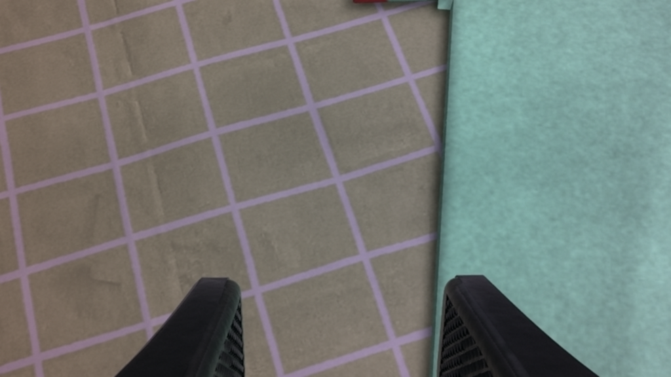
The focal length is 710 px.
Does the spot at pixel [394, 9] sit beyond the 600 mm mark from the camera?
Nope
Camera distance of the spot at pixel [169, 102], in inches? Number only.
13.3
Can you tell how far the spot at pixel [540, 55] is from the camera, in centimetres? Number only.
33.4
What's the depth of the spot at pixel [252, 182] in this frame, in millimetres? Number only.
320
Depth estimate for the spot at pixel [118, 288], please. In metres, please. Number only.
0.303
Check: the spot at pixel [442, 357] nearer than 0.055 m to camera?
Nope
